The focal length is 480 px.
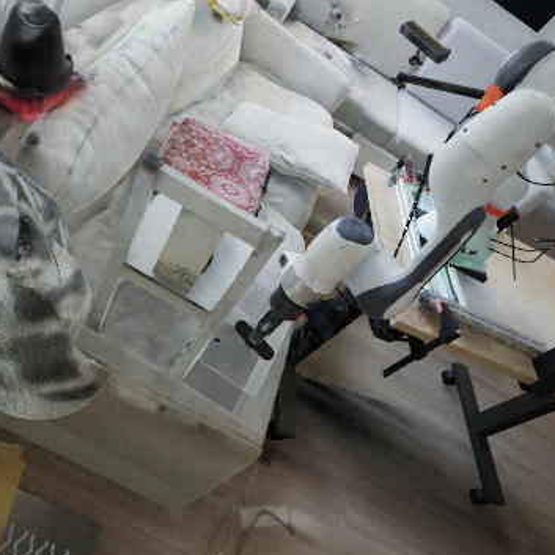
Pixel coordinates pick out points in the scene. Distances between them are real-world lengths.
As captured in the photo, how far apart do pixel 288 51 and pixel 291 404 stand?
1.659m

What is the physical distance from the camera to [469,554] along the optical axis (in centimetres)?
187.8

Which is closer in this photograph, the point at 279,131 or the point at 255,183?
the point at 255,183

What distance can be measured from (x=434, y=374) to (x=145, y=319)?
5.395 ft

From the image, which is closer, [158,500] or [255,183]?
[158,500]

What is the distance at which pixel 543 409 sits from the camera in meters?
1.966

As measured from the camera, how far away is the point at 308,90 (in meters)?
2.467

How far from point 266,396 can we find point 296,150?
99.7 cm

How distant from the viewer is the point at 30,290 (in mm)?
678

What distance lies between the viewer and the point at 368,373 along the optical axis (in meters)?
2.160

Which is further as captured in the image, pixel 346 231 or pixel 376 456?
pixel 376 456

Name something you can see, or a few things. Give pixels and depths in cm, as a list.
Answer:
- white wooden chair (184, 239): 86.5 cm
- white cushion (321, 164): 186.1 cm
- grey patterned cloth (33, 247): 69.4 cm
- off-white back cushion (79, 142): 90.9 cm

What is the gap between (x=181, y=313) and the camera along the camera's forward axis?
1.253 meters

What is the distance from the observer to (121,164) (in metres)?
1.092

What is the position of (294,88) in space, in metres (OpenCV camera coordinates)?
(0.060, -0.925, 2.478)

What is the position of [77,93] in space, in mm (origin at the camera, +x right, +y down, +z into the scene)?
(-432, -394, 994)

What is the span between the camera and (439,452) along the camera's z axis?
83.25 inches

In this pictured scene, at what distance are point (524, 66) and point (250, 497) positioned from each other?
1300 mm
